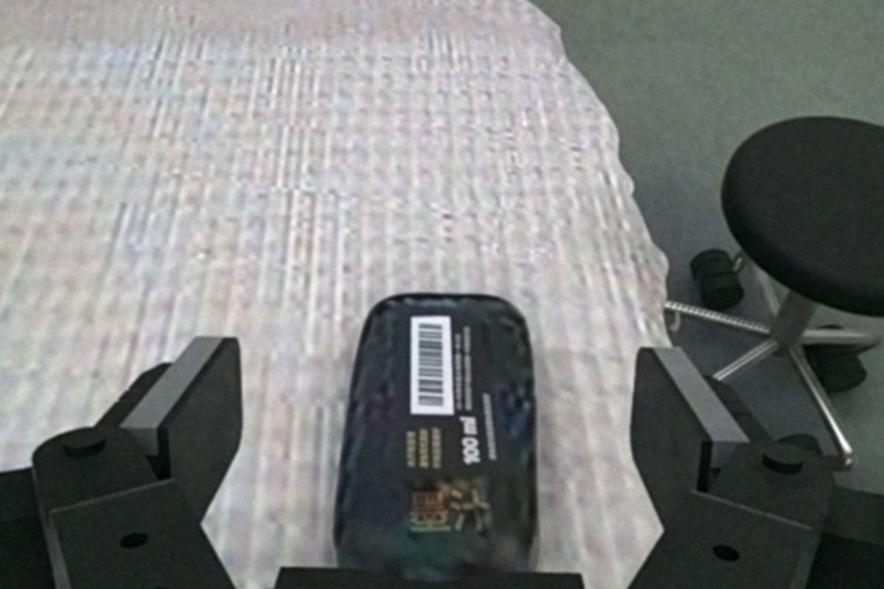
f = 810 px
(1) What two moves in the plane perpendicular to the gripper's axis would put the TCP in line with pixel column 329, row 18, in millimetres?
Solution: Left by 51 mm, then up by 69 mm
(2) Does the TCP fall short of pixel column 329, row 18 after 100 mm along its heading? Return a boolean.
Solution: True
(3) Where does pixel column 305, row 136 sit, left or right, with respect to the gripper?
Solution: Left
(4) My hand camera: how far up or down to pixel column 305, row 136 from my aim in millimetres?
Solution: Up by 25 mm
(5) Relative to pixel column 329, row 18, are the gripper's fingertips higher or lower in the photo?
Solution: Lower
